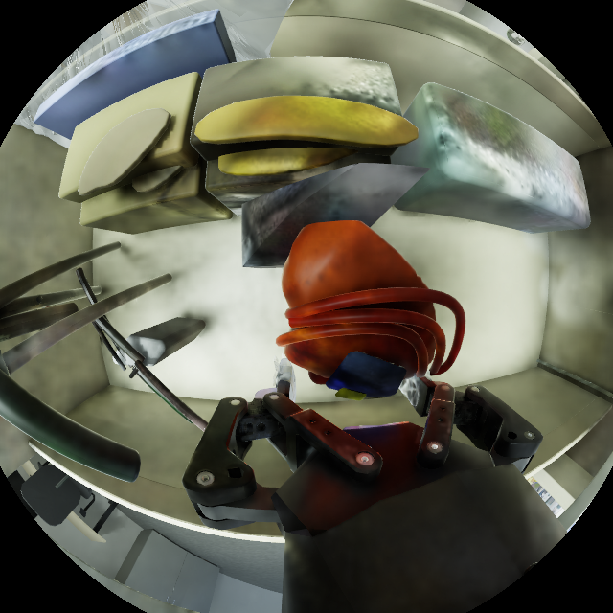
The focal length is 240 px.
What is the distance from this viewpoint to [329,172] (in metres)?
0.10

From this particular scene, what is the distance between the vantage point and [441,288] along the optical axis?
8.88 inches

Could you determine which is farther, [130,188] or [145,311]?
[145,311]

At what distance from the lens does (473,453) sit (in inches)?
2.45

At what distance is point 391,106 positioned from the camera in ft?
0.32

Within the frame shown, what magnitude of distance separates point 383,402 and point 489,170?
0.23m

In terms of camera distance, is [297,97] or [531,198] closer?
[297,97]

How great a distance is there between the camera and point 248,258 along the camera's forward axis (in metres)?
0.15

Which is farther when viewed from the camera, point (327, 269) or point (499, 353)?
point (499, 353)

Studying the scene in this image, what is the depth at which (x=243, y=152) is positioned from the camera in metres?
0.12

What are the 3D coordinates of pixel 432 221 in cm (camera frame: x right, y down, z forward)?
(13.2, -8.9, 21.6)

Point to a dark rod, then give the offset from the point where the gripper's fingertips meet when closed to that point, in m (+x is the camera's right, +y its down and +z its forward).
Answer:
(113,452), offset (-0.109, 0.015, -0.114)

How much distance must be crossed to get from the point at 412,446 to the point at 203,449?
0.251ft

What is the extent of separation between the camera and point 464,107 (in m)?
0.10

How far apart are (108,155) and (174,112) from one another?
49mm

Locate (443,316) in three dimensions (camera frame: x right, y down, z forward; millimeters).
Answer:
(150, 11, 230)

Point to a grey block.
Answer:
[161,342]

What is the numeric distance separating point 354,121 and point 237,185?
0.263ft

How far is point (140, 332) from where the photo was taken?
0.511ft
